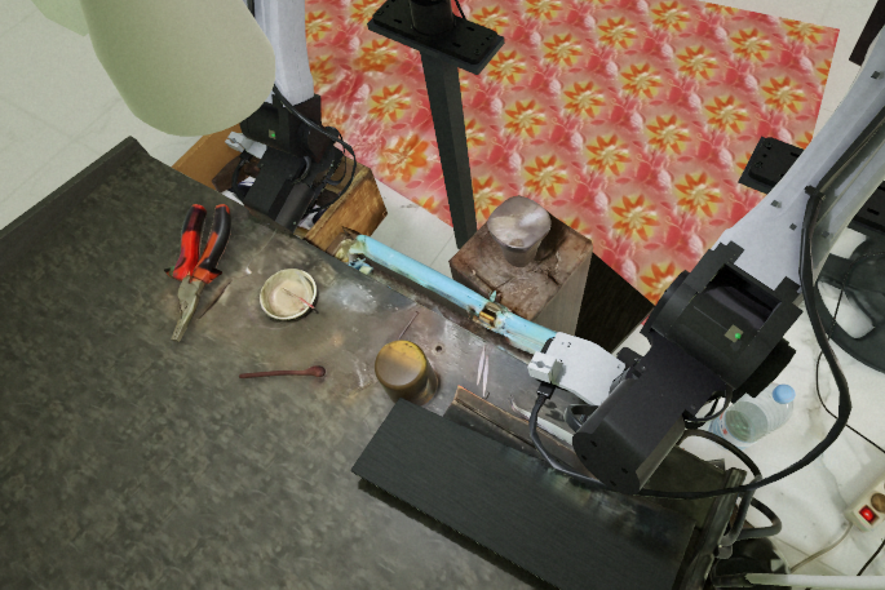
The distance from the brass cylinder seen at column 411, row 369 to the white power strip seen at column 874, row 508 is 108.8 centimeters.
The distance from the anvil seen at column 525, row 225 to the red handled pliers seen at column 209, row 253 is 40.4 centimeters.
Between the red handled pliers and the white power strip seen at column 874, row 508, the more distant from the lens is the white power strip.
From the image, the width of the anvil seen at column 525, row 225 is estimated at 7.6 centimeters.
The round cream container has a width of 7.0 centimeters.
